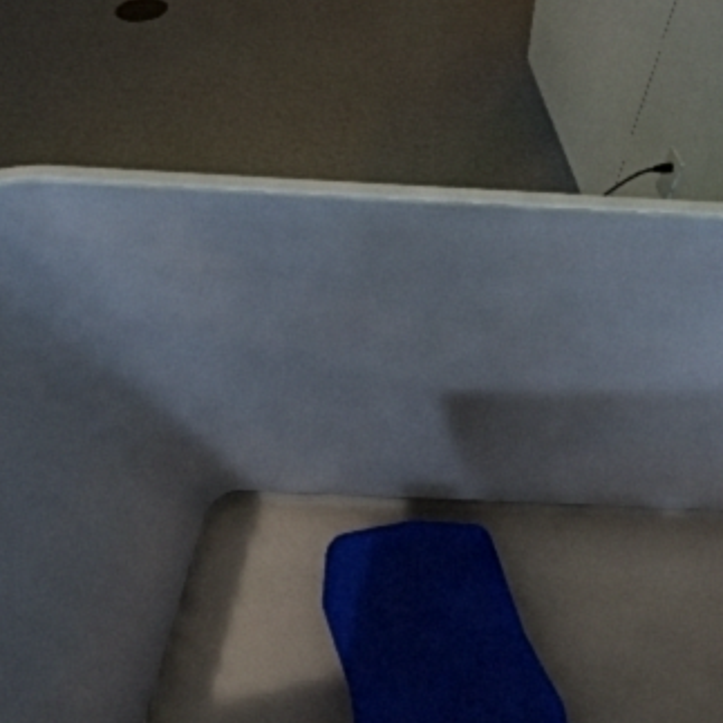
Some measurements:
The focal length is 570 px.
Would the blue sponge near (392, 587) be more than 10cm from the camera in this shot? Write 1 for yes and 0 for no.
1
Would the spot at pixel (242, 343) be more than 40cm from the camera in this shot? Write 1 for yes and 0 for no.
0
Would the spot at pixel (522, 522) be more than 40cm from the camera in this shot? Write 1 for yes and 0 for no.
0
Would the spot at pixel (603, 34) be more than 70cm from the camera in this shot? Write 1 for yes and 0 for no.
1
